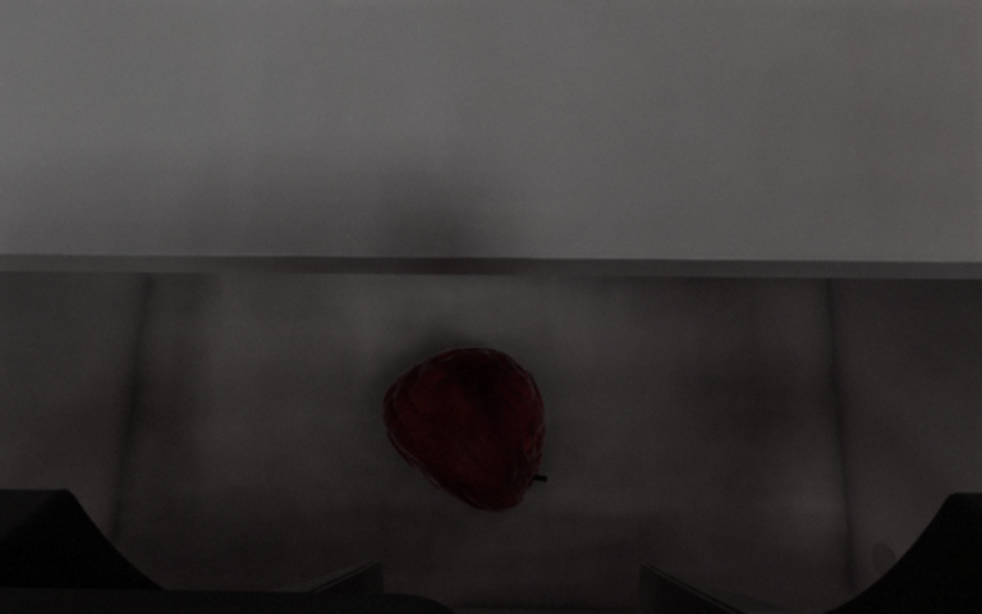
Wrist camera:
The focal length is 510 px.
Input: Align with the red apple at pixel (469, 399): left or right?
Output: left
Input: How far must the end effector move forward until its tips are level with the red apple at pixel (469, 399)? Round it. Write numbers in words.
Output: six centimetres
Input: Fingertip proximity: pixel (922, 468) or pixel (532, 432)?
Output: pixel (532, 432)
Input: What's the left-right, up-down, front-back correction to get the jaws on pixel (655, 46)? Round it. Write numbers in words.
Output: right: three centimetres / up: fourteen centimetres / forward: two centimetres
